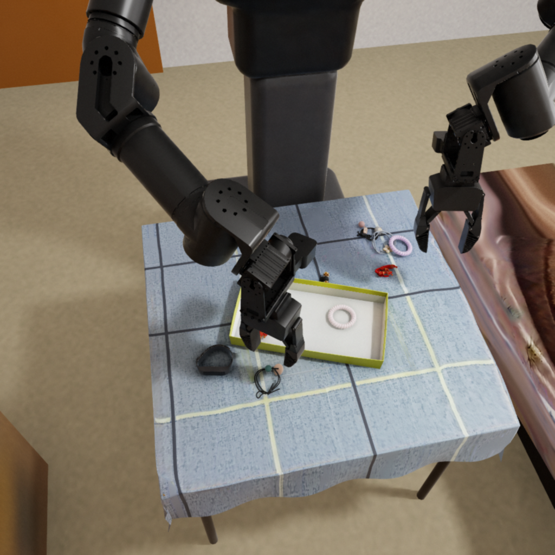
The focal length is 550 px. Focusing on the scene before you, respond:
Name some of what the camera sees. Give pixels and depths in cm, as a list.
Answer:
- pink spiral hair tie (330, 317): 107.4 cm
- black fitness band (221, 370): 99.2 cm

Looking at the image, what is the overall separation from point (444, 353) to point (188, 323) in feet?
1.610

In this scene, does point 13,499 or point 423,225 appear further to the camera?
point 13,499

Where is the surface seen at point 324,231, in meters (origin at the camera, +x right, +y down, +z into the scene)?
(0.106, -0.102, 1.230)

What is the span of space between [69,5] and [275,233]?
1.981 meters

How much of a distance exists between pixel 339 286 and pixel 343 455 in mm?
332

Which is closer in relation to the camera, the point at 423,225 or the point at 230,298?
the point at 423,225

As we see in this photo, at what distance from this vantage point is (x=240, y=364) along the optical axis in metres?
1.020

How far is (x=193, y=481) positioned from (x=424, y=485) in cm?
67.1

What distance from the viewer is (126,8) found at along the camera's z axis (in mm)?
782

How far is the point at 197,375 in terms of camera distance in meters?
1.004

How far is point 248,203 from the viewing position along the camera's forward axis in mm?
732

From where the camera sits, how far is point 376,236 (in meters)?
1.211

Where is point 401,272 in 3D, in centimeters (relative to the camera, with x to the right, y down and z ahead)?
(26.1, -1.1, 116.0)

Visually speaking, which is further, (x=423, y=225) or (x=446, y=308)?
(x=446, y=308)

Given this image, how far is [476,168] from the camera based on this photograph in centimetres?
87.5

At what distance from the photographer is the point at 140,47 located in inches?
96.22

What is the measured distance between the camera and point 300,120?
3.798ft
